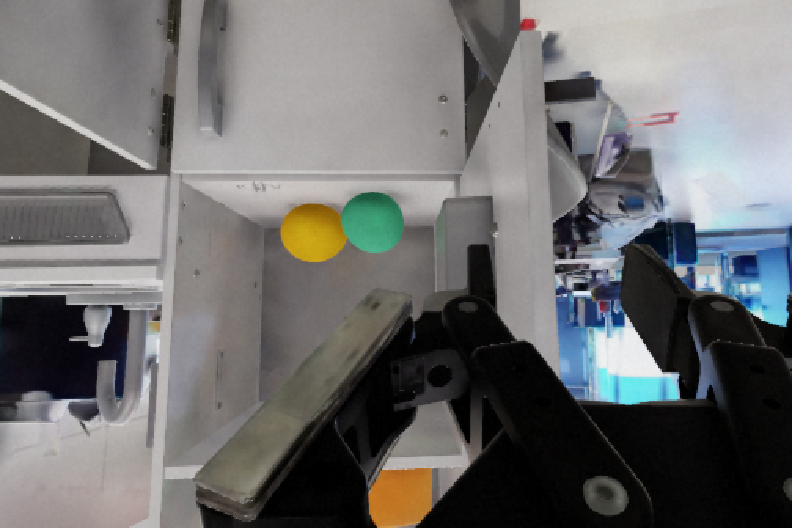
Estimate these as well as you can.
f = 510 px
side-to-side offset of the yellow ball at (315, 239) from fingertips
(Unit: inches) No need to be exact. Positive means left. +7
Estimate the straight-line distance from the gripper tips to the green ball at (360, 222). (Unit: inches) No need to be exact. 13
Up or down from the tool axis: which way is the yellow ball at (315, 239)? down
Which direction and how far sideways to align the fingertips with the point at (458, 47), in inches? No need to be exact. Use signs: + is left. +1
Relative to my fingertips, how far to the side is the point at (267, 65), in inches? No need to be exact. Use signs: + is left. +8
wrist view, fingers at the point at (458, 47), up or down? up
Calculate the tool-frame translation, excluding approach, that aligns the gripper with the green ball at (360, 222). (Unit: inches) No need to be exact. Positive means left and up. (+5, -4)
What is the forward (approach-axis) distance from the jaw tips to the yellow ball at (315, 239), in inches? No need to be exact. 13
